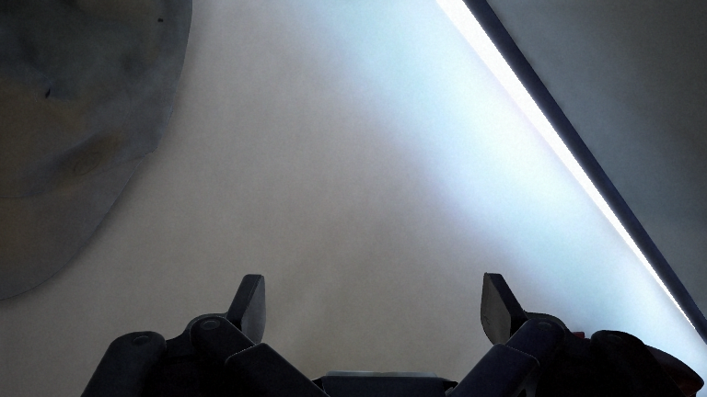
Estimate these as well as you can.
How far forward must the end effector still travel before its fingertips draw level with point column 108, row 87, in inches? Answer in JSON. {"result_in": 1.9}
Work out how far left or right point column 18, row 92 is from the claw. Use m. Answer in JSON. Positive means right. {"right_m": -0.152}
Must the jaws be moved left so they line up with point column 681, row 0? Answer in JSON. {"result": false}
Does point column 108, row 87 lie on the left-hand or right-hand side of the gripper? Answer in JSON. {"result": "left"}
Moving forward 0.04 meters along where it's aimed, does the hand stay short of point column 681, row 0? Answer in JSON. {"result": true}
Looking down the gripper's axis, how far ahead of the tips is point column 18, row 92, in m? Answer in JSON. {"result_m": 0.028}
